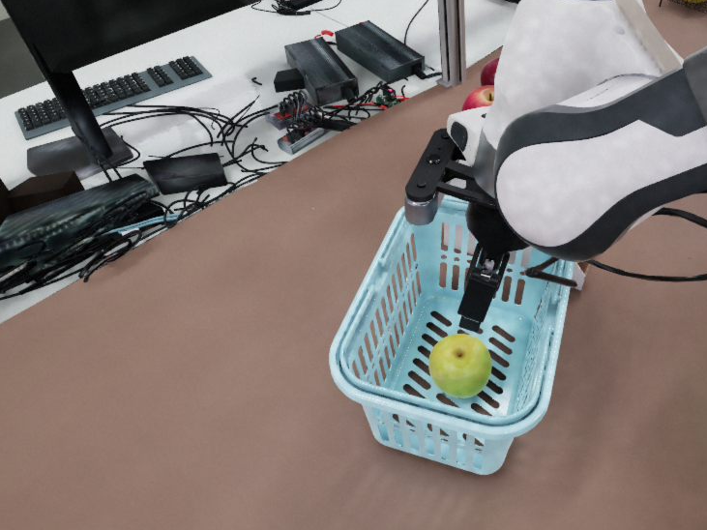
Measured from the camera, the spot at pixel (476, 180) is 49.8 centimeters away.
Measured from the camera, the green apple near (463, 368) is 70.4 centimeters away.
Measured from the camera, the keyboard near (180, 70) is 145.5 centimeters away.
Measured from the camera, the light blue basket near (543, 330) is 62.1 centimeters away.
